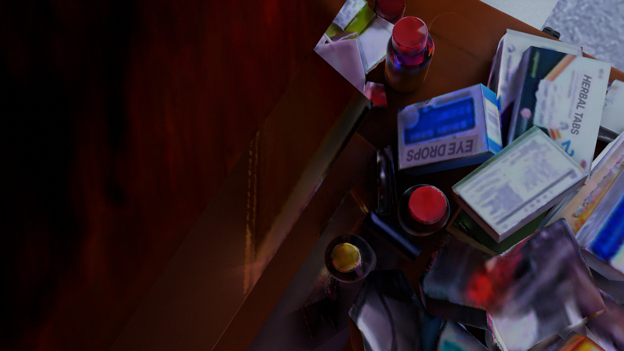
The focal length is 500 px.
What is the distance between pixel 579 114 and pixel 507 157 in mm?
79

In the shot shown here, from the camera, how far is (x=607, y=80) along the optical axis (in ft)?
1.402

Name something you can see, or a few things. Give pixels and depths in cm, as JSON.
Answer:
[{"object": "crinkled plastic bag", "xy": [517, 293], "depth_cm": 40.1}, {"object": "yellow capped bottle", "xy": [357, 254], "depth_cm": 33.2}, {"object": "dark bottle", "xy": [413, 74], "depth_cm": 46.0}]

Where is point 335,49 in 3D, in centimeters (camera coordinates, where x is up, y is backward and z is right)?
(12.4, -49.1, 2.3)

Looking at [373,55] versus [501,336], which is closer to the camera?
[501,336]

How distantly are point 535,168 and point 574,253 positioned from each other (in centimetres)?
7.2

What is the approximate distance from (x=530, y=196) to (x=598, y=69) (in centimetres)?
13.5

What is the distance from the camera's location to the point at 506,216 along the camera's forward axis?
393 millimetres

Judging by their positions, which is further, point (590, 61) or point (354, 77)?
point (354, 77)

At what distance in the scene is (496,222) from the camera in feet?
1.290

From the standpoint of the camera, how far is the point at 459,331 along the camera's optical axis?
44.1 centimetres

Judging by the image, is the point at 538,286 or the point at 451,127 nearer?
the point at 538,286

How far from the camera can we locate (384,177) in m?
0.489

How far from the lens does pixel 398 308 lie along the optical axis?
0.407 metres

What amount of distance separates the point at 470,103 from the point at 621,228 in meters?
0.152

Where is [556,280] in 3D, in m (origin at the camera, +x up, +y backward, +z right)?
(-0.083, -0.395, 0.192)

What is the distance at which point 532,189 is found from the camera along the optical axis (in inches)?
15.58

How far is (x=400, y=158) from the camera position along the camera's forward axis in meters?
0.473
